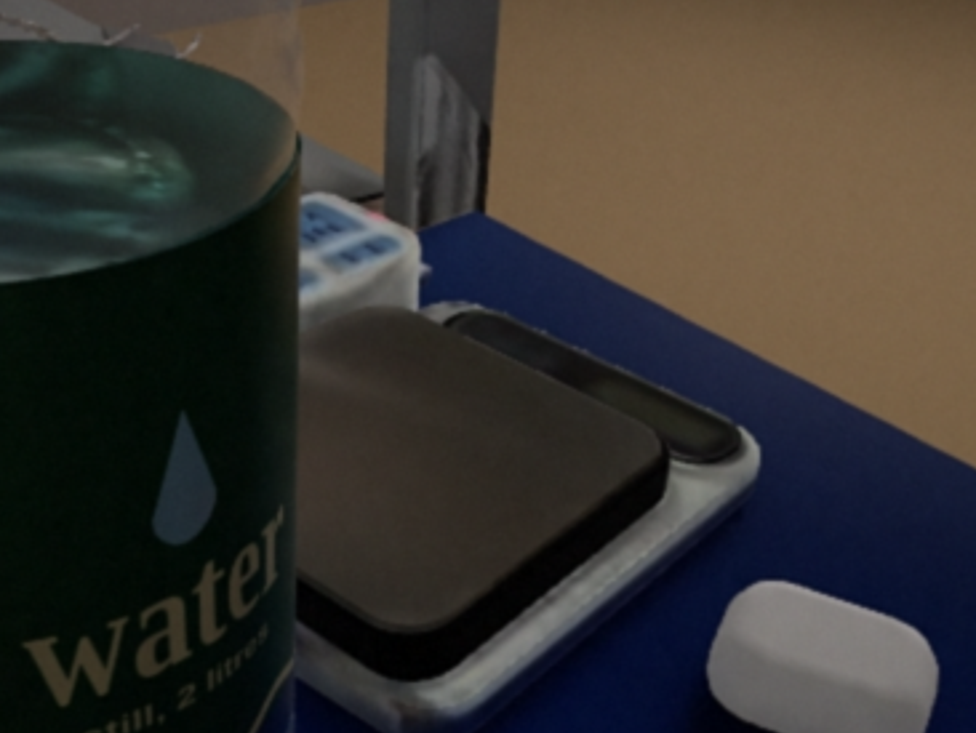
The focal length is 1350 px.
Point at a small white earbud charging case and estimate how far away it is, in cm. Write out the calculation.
Pixel: (772, 635)
Opposite edges: (717, 637), (930, 707)
Size in pixels = sqrt((930 - 717)^2 + (707 - 637)^2) = 224 px
Actual size ≈ 5.8 cm
Distance = focal length * actual size / size in pixels = 1350 * 5.8 / 224 = 35.0 cm
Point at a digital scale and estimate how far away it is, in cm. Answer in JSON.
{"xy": [452, 601], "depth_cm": 36.0}
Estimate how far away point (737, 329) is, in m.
2.137
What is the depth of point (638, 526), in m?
0.421
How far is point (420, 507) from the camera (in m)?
0.394
